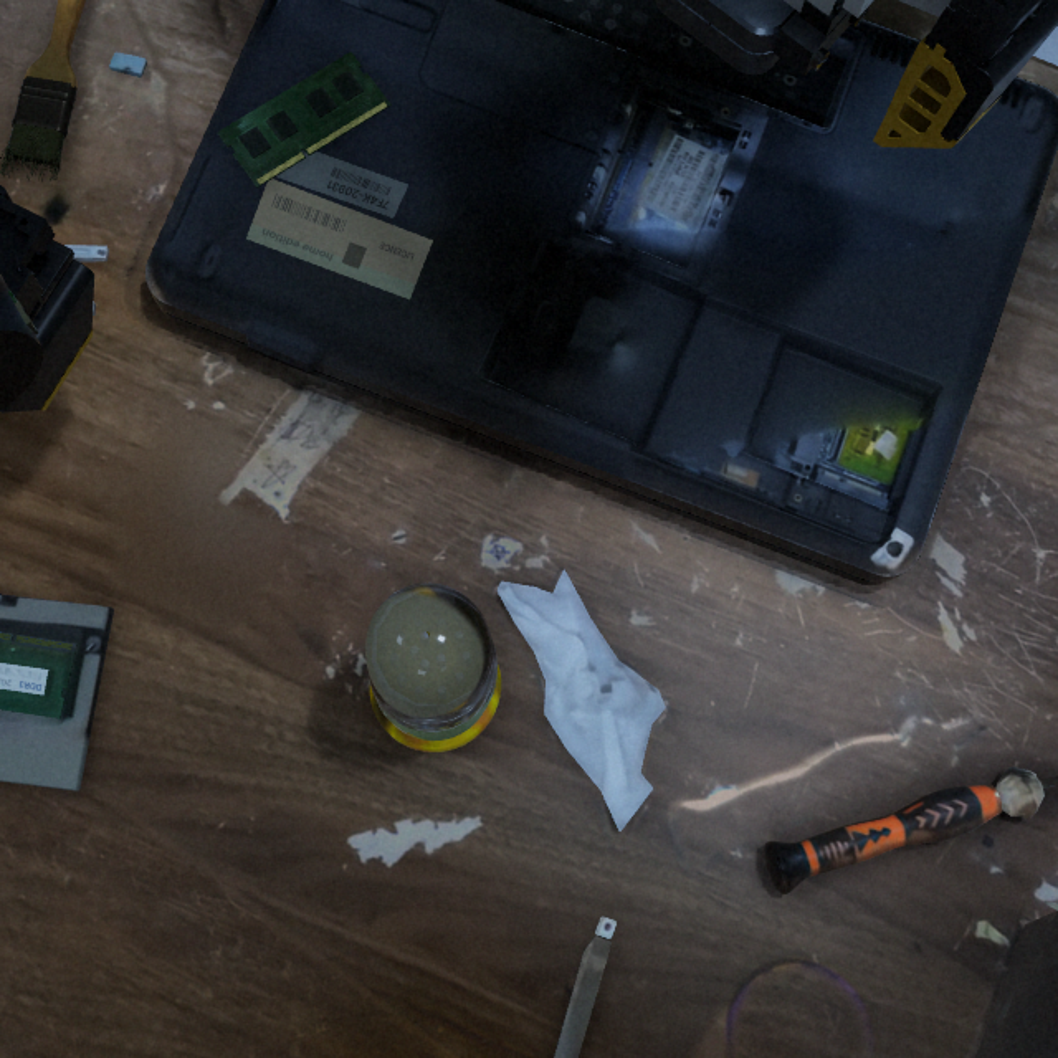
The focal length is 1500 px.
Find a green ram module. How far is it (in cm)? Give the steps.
Position in the image: (265, 139)
Edges: (237, 160), (371, 77)
Span in the image = sqrt((371 - 237)^2 + (160 - 77)^2) = 158 px
Physical span ≈ 6.8 cm
Depth = focal length * physical span / span in the image = 1500 * 6.8 / 158 = 64.6 cm
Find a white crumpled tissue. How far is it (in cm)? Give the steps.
Position in the image: (617, 728)
Edges: (545, 716), (624, 665)
Span in the image = sqrt((624 - 545)^2 + (716 - 665)^2) = 94 px
Physical span ≈ 3.9 cm
Depth = focal length * physical span / span in the image = 1500 * 3.9 / 94 = 62.2 cm
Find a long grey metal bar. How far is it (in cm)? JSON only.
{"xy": [592, 951], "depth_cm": 59.0}
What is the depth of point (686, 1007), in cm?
58.9
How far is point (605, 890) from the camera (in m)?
0.60
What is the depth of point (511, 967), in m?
0.59
